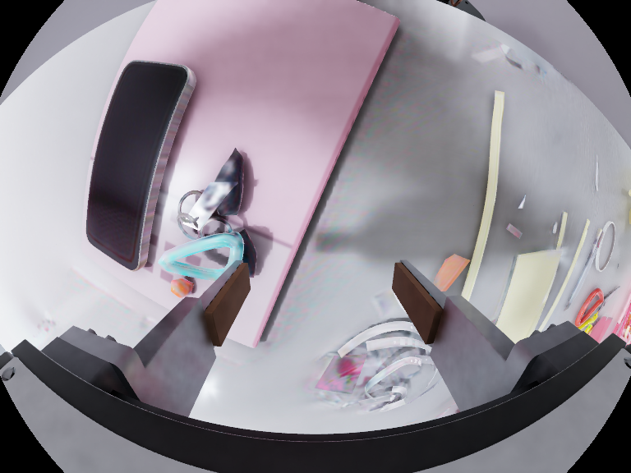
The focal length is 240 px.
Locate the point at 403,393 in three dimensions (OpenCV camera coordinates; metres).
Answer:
(0.091, 0.164, 0.198)

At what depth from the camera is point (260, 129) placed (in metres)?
0.139

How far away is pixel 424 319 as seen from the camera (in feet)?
0.251

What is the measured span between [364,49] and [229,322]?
17.7 cm

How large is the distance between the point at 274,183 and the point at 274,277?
65mm

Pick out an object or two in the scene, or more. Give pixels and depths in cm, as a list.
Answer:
- orange paper scrap [444, 279]: 17.6 cm
- curled strip [395, 365]: 17.6 cm
- yellow paper sheet [542, 263]: 17.3 cm
- long yellow paper strip [488, 206]: 15.8 cm
- smartphone [127, 183]: 13.3 cm

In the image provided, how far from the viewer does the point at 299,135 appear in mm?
140

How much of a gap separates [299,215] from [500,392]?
0.139 metres

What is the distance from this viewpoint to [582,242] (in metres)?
0.168

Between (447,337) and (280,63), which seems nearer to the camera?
(447,337)

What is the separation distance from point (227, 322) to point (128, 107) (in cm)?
16.9

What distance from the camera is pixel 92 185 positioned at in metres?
0.132

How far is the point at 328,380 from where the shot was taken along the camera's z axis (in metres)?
0.204

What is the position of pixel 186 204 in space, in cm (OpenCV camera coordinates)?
(-9.2, -2.2, 15.1)

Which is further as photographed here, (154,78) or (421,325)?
(154,78)

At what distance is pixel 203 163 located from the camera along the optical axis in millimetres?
144

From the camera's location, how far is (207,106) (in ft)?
0.437

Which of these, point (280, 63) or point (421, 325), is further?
point (280, 63)
